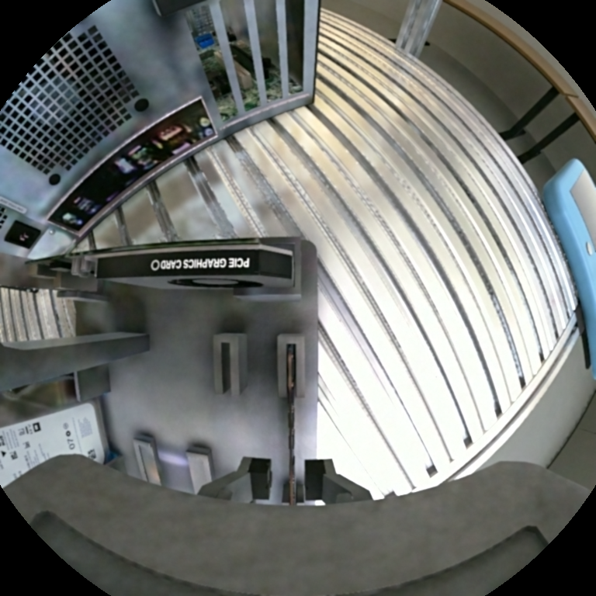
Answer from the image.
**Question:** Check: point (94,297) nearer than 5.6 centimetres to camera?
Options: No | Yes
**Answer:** No

